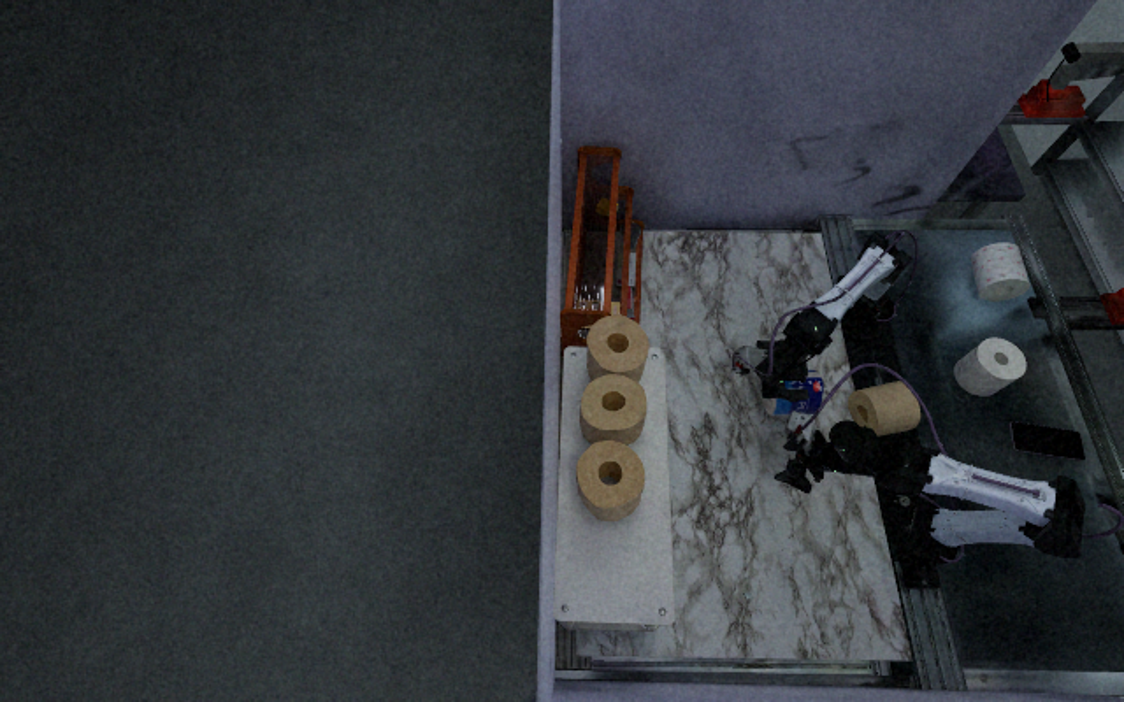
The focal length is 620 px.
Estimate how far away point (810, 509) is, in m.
1.425
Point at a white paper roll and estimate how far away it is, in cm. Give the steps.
Pixel: (991, 372)
Edge pixels: (976, 347), (1003, 387)
Size in the image = sqrt((1003 - 976)**2 + (387 - 347)**2) = 48 px
Physical size ~ 11.2 cm
Depth = focal length * physical size / size in the image = 620 * 11.2 / 48 = 144.7 cm
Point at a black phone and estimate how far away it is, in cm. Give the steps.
Pixel: (1044, 443)
Edge pixels: (1010, 435), (1083, 447)
Size in the image = sqrt((1083 - 1010)**2 + (447 - 435)**2) = 74 px
Physical size ~ 16.7 cm
Depth = focal length * physical size / size in the image = 620 * 16.7 / 74 = 139.9 cm
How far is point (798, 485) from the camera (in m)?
1.269
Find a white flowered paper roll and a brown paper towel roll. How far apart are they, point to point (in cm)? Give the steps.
White flowered paper roll: at (1000, 281), depth ~ 158.5 cm
Brown paper towel roll: at (606, 348), depth ~ 110.7 cm
Gap across the image ~ 105.9 cm
Depth gap = 158.5 - 110.7 = 47.8 cm
Distance = sqrt(gap across the image**2 + depth gap**2) = sqrt(105.9**2 + 47.8**2) = 116.2 cm
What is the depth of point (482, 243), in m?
2.732
